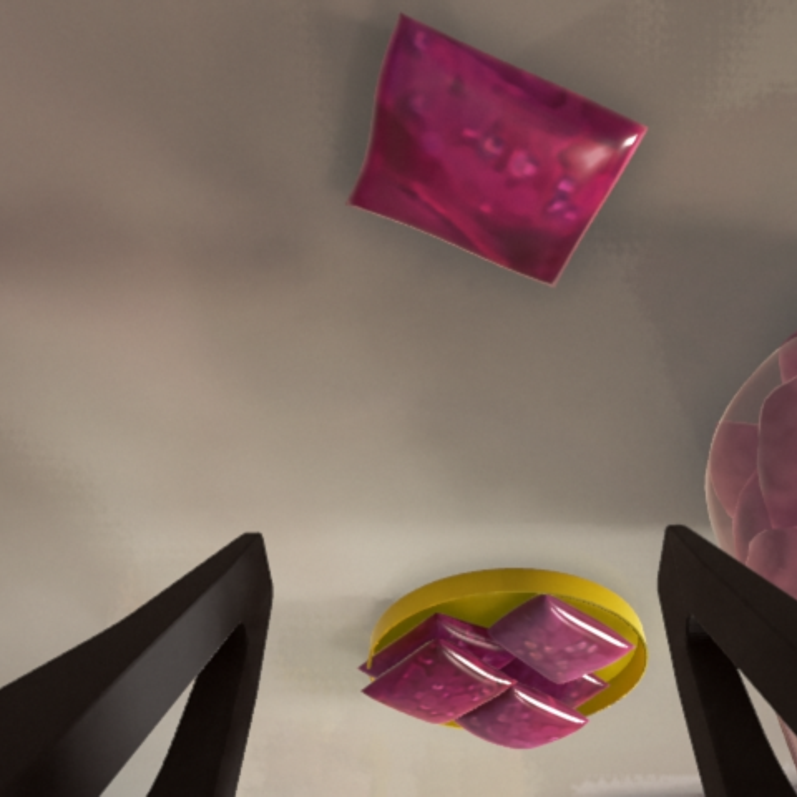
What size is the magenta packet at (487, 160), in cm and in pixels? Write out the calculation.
Real size: about 5.3 cm
Edges: (372, 108), (597, 211)
Size in the image = sqrt((597 - 372)^2 + (211 - 108)^2) = 247 px
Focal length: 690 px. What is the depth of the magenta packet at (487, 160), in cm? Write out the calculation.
Distance from the camera = focal length * real size / size in the image = 690 * 5.3 / 247 = 14.8 cm
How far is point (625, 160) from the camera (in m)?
0.149
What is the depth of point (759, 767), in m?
0.094
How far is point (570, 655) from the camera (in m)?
0.270
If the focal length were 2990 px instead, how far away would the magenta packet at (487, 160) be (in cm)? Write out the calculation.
Distance from the camera = focal length * real size / size in the image = 2990 * 5.3 / 247 = 64.2 cm
